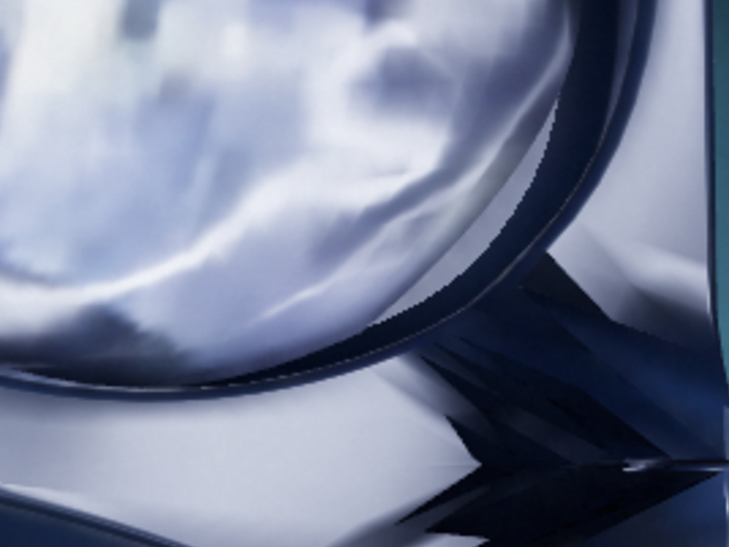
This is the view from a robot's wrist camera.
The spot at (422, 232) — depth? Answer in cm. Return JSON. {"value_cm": 19.3}
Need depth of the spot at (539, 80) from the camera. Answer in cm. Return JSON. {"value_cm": 19.5}
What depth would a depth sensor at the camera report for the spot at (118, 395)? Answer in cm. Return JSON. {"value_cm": 17.1}
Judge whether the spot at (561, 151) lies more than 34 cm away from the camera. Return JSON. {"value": false}
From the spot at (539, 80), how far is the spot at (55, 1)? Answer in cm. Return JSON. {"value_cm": 5.1}
